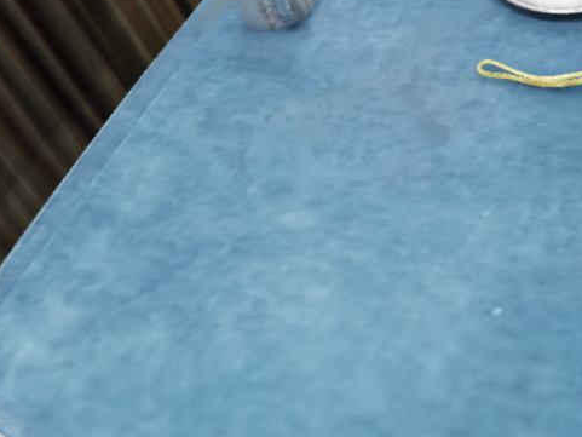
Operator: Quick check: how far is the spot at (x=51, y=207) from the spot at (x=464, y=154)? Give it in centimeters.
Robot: 32.2 cm
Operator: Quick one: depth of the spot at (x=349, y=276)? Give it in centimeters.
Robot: 58.4 cm
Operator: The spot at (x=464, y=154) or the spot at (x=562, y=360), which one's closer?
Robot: The spot at (x=562, y=360)
